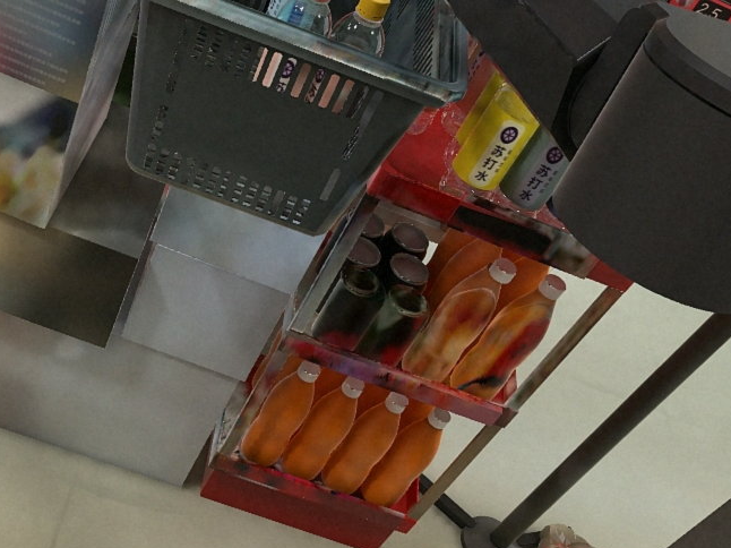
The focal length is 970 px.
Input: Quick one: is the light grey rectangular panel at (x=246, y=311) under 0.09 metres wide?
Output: Nope
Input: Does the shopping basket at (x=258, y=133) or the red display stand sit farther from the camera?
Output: The red display stand, it's more distant.
